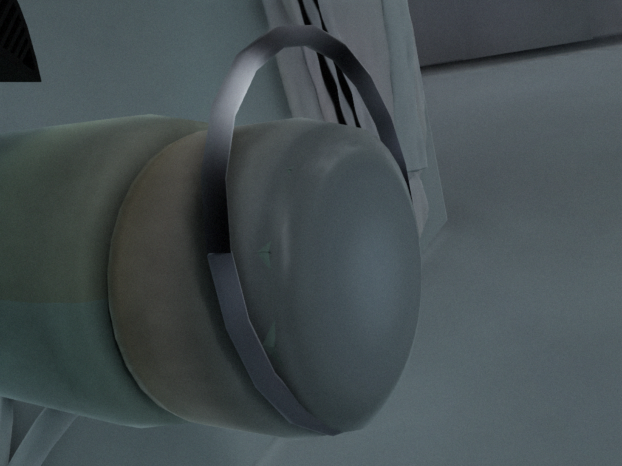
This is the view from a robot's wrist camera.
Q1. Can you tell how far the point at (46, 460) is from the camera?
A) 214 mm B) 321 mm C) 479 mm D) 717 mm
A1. B) 321 mm

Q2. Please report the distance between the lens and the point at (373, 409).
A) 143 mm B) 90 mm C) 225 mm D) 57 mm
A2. A) 143 mm

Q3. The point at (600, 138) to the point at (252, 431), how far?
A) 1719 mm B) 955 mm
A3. B) 955 mm

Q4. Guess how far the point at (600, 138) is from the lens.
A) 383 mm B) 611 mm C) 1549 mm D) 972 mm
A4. D) 972 mm

